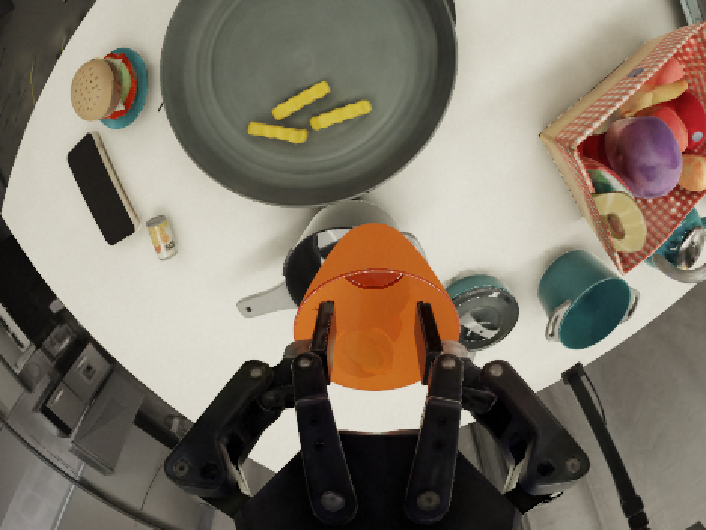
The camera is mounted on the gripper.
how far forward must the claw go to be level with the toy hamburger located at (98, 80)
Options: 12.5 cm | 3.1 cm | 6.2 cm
12.5 cm
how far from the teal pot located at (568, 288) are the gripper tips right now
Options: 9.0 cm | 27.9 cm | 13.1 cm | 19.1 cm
27.9 cm
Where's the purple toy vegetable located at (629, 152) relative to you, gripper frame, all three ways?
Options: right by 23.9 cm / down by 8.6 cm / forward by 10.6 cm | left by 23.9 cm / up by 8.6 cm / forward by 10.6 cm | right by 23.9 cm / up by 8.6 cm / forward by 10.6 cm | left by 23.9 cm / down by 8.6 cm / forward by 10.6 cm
right by 23.9 cm / up by 8.6 cm / forward by 10.6 cm
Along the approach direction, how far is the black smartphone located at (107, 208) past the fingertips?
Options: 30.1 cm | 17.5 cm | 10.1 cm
17.5 cm
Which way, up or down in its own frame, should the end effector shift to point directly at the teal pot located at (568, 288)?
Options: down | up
down
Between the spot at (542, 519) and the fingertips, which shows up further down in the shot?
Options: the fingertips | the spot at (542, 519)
the spot at (542, 519)
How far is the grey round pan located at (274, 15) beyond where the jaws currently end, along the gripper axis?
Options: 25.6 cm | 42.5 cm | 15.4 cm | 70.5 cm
15.4 cm
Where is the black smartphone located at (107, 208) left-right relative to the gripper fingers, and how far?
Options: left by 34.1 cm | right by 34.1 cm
left by 34.1 cm
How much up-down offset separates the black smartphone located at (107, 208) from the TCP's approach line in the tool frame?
Up by 1.0 cm.
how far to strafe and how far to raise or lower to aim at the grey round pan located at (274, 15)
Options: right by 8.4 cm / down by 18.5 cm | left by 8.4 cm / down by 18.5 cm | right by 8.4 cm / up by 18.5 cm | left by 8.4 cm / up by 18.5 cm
left by 8.4 cm / up by 18.5 cm
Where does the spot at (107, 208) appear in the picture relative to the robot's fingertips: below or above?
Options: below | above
above
